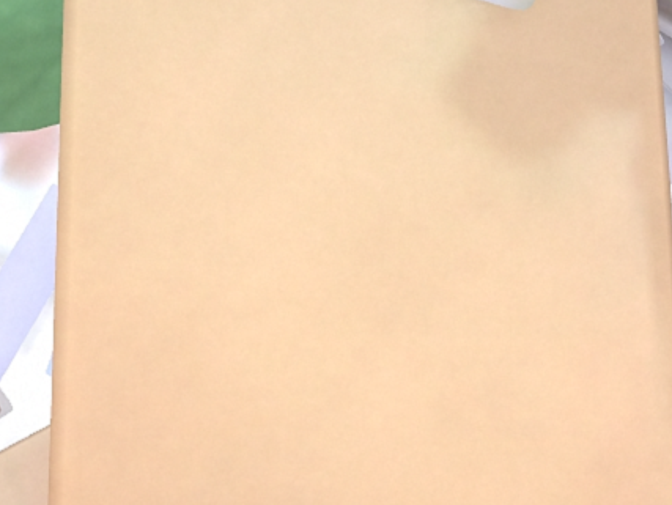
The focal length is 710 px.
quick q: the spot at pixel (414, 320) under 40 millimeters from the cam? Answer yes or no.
no
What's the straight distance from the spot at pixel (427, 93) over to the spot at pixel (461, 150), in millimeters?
8 millimeters
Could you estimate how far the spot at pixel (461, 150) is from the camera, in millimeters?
83 millimeters
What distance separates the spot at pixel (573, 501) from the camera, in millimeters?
75 millimeters
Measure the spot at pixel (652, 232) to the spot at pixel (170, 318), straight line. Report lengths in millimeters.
56 millimeters
